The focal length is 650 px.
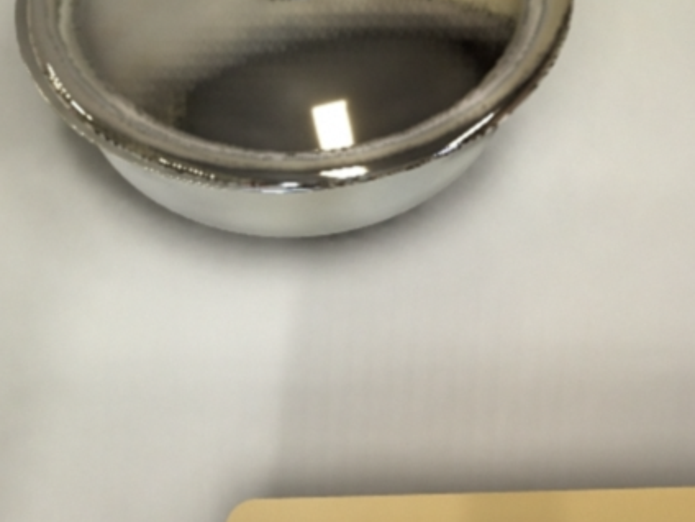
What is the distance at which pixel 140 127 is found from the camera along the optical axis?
0.097 metres

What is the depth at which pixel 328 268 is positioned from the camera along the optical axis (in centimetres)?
11.8

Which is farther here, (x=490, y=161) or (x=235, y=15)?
(x=490, y=161)

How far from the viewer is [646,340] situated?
0.112 m

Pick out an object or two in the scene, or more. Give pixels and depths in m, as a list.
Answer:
- lid [343, 41]: 0.103 m
- small silver pan [327, 209]: 0.107 m

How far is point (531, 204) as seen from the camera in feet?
0.410

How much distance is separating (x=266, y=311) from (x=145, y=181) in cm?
3.1

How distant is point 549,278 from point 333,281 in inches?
1.52

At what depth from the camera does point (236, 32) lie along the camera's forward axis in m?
0.103

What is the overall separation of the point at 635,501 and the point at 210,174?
0.067 meters

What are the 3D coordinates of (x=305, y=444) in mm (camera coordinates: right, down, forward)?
(-7, 29, 104)

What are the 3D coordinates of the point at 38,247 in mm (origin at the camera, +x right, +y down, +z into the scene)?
(-58, -3, 120)

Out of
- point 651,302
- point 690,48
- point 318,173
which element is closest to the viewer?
point 318,173

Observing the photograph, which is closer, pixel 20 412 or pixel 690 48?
pixel 20 412

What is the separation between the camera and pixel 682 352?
4.39 inches

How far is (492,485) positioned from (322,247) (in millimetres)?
49

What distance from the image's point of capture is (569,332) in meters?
0.113

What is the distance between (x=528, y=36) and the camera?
10.7 centimetres
